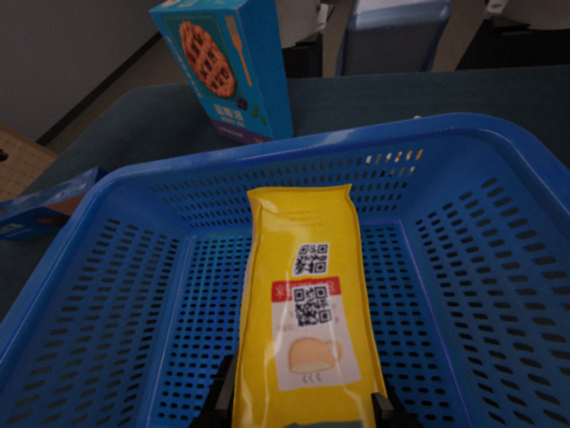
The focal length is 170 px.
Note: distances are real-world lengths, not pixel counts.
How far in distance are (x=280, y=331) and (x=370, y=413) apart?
0.160 ft

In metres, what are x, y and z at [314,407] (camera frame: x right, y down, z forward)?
(0.013, 0.082, 0.073)

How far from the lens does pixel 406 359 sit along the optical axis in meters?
0.145

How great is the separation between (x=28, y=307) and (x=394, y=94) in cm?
47.9

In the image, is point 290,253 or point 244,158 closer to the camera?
point 290,253

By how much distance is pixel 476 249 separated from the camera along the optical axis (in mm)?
175

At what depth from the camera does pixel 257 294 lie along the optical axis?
0.295ft

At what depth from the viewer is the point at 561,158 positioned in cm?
19.8

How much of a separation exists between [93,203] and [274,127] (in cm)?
21.2

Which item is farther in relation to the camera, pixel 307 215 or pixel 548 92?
pixel 548 92

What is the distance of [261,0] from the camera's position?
0.153 m

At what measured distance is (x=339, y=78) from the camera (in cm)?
34.1

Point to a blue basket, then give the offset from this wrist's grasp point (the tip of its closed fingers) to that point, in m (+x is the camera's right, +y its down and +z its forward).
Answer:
[483,145], offset (0.128, -0.136, 0.014)

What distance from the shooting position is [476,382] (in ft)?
0.413

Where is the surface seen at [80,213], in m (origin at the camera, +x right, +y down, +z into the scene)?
(-0.178, 0.000, 0.151)

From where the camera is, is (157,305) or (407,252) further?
(157,305)

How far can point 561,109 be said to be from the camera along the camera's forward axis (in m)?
0.224

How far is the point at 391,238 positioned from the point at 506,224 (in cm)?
8.5
